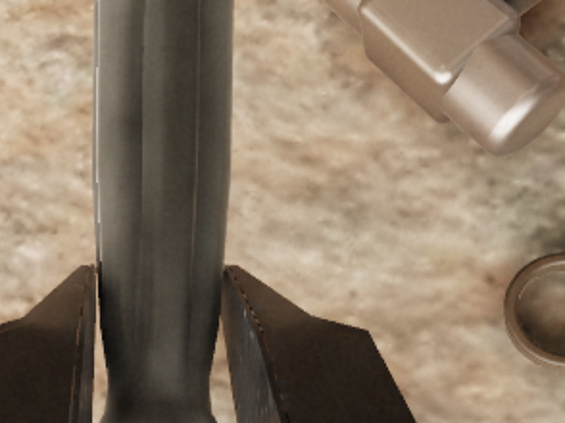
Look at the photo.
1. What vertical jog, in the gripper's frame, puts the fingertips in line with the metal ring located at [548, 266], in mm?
Down by 45 millimeters.
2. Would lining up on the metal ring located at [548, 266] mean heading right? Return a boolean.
True
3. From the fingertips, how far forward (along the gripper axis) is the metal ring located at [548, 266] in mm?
~104 millimeters.
